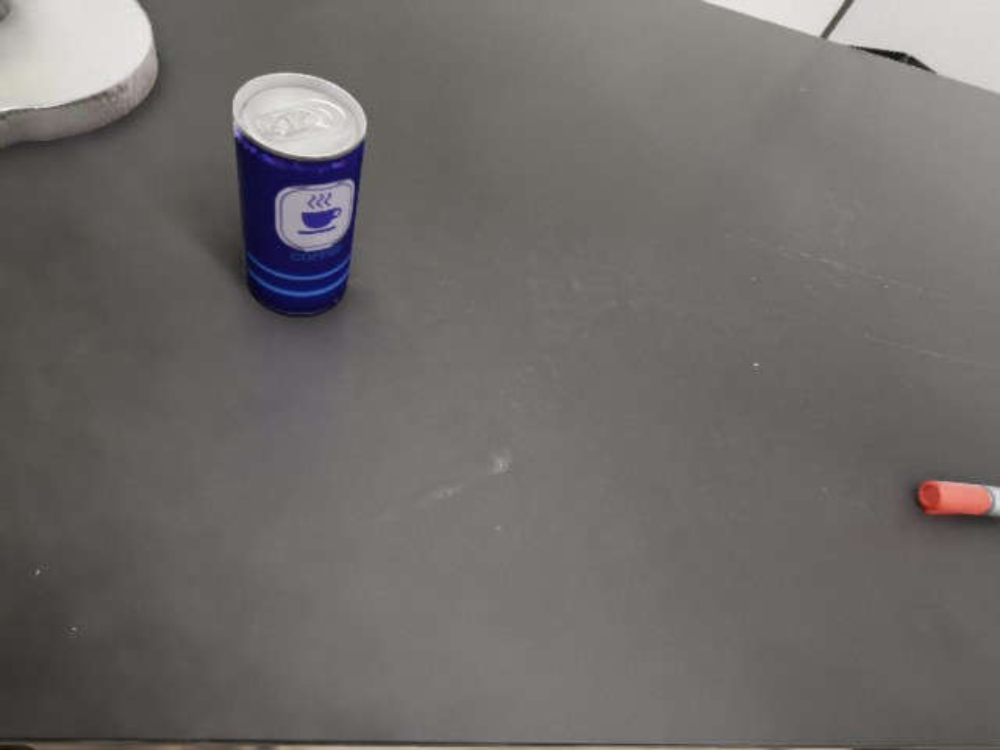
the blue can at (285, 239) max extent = 114 mm
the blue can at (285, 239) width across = 50 mm
